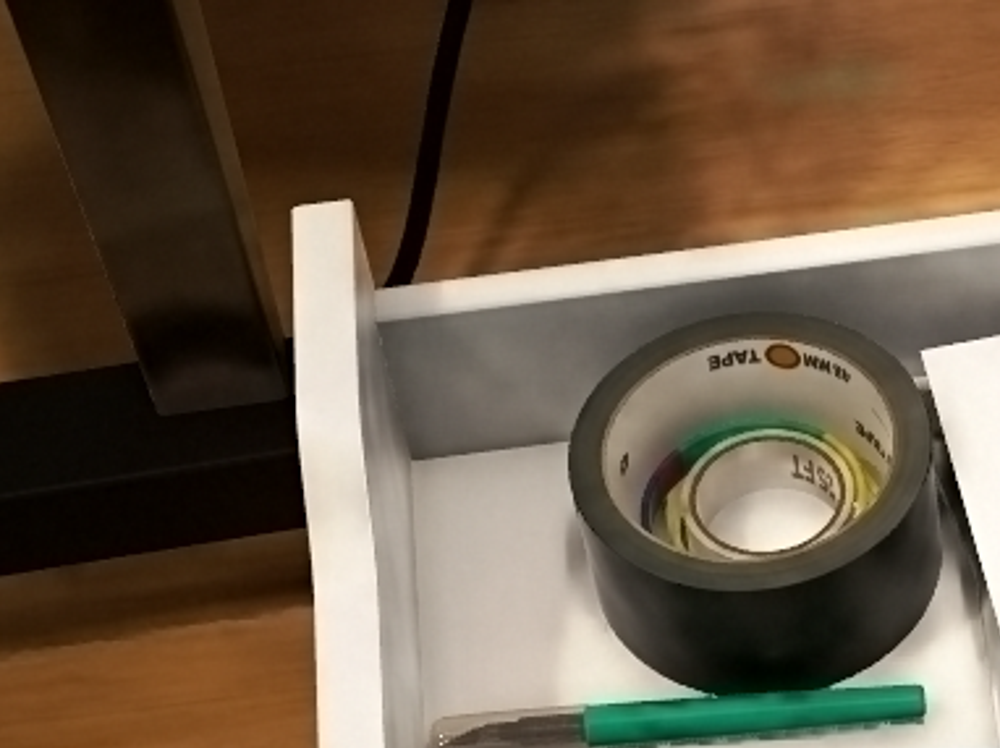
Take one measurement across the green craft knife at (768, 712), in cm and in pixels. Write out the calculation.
True size ≈ 9.0 cm
Opposite edges: (589, 726), (926, 700)
Apparent size = √((926 − 589)² + (726 − 700)²) = 338 px
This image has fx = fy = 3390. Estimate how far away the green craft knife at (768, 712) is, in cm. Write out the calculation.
Depth = focal length × true size / apparent size = 3390 × 9.0 / 338 = 90.3 cm
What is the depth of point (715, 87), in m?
1.775
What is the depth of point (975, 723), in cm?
91.7
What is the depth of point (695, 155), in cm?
174.7
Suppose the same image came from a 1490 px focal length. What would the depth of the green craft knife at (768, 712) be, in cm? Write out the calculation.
Depth = focal length × true size / apparent size = 1490 × 9.0 / 338 = 39.7 cm
